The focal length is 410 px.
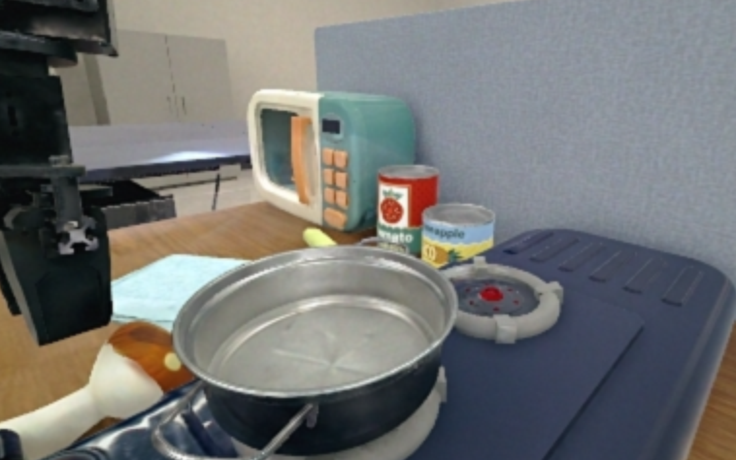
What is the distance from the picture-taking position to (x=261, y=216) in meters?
0.576

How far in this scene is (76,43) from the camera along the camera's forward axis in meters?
0.180

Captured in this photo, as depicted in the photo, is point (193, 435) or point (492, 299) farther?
point (492, 299)

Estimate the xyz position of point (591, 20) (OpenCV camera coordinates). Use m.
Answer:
(0.193, -0.179, 0.317)

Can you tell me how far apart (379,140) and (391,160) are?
0.101 ft

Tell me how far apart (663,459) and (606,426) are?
0.020 metres

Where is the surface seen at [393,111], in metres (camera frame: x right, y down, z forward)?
(0.037, -0.138, 0.473)

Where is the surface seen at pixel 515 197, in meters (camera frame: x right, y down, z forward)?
(0.162, -0.035, 0.414)

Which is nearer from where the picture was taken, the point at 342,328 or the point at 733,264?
the point at 342,328

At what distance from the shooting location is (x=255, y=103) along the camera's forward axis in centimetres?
57.3

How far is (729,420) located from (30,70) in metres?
0.357

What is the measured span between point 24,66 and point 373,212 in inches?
13.48

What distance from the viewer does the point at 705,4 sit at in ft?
0.833

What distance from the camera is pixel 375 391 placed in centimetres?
12.5

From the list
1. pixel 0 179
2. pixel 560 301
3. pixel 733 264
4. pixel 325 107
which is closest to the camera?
pixel 0 179

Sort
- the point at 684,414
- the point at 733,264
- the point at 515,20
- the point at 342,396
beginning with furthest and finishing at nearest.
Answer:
the point at 515,20, the point at 733,264, the point at 684,414, the point at 342,396

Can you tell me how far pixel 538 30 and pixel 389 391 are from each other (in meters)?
0.361

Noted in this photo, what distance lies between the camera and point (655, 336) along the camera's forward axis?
19.7cm

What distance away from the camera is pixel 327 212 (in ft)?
1.647

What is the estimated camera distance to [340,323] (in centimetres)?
19.8

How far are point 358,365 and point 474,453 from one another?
5.5 cm

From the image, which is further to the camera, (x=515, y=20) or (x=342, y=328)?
(x=515, y=20)

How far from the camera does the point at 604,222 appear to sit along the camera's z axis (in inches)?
13.61
